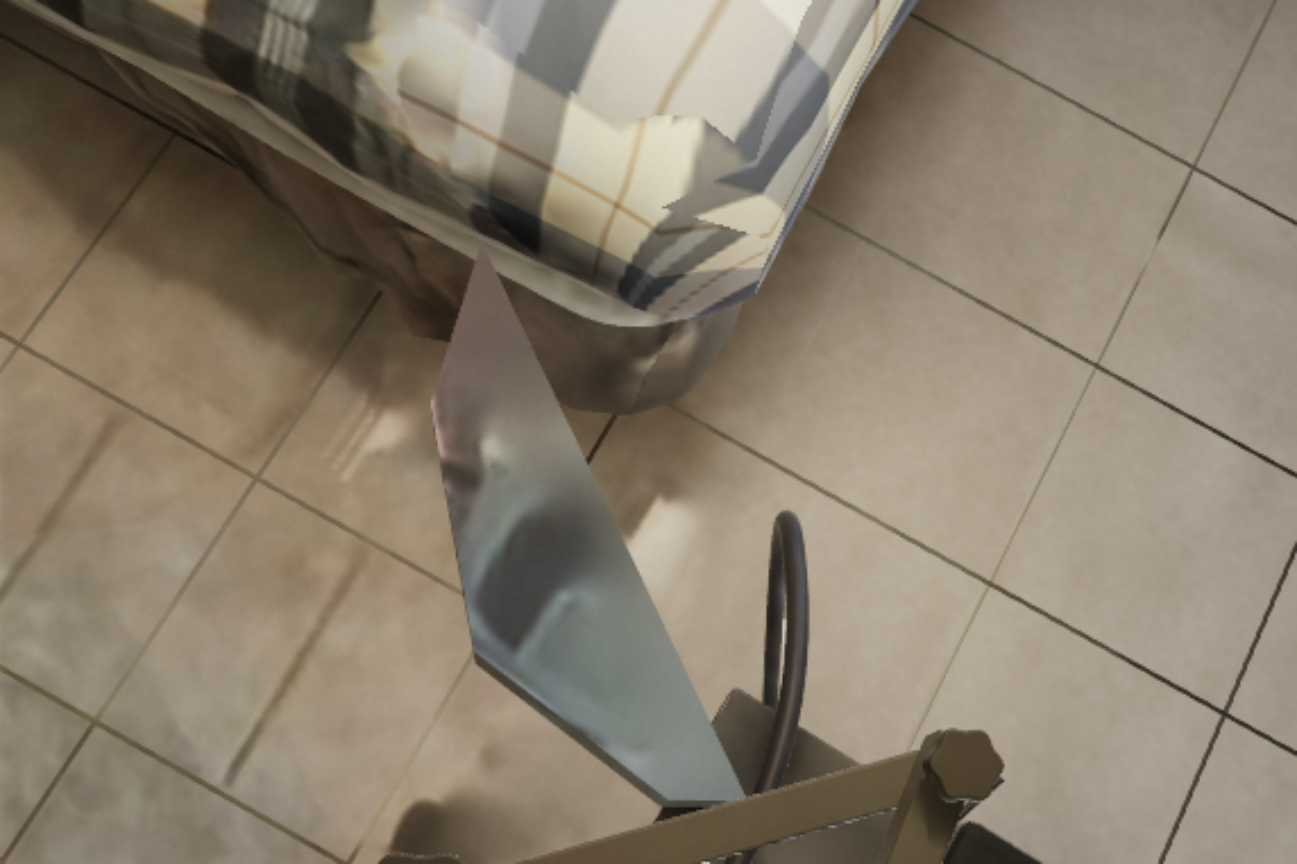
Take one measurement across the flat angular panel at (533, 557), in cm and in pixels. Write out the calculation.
Real size ≈ 11.1 cm
Edge pixels: (462, 592), (614, 519)
Size in pixels = √((614 - 462)² + (592 - 519)²) = 169 px
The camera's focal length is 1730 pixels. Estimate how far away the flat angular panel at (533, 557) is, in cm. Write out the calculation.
Distance = focal length · real size / size in pixels = 1730 · 11.1 / 169 = 113.6 cm
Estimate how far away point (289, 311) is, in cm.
203.2
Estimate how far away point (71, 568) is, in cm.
191.4
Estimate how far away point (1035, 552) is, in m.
2.06
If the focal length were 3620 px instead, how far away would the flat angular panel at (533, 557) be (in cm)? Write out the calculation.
Distance = focal length · real size / size in pixels = 3620 · 11.1 / 169 = 237.8 cm
